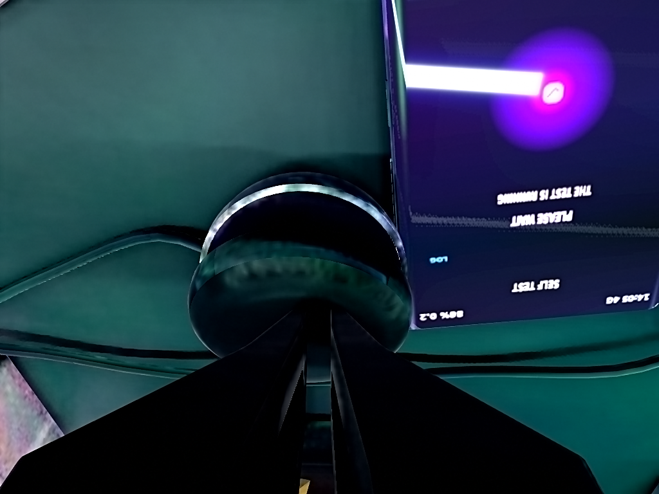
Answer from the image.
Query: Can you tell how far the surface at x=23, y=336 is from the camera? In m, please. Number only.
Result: 0.171
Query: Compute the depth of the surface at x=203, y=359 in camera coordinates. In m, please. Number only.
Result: 0.176
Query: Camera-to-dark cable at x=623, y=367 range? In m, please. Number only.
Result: 0.161
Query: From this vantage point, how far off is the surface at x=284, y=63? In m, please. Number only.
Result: 0.126
